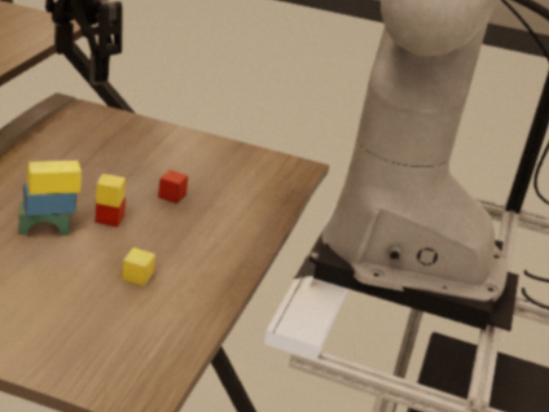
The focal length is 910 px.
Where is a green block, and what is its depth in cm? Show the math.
Pixel: (65, 220)
Endpoints: (19, 218), (69, 219)
Size in pixels = √((69 − 19)² + (219 − 218)²) = 50 px
True size ≈ 6.0 cm
Distance from the camera = focal length × true size / size in pixels = 910 × 6.0 / 50 = 109.2 cm
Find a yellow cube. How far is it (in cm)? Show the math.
Pixel: (144, 261)
Endpoints: (133, 283), (143, 250)
Size in pixels = √((143 − 133)² + (283 − 250)²) = 34 px
True size ≈ 4.1 cm
Distance from the camera = focal length × true size / size in pixels = 910 × 4.1 / 34 = 109.7 cm
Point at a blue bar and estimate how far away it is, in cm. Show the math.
Pixel: (61, 204)
Endpoints: (23, 200), (76, 200)
Size in pixels = 76 − 23 = 53 px
True size ≈ 6.3 cm
Distance from the camera = focal length × true size / size in pixels = 910 × 6.3 / 53 = 108.2 cm
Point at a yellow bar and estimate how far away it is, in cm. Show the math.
Pixel: (39, 182)
Endpoints: (27, 177), (81, 177)
Size in pixels = 81 − 27 = 54 px
True size ≈ 6.3 cm
Distance from the camera = focal length × true size / size in pixels = 910 × 6.3 / 54 = 106.2 cm
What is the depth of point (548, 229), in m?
1.338
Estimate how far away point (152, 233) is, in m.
1.136
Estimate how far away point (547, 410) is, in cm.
129.1
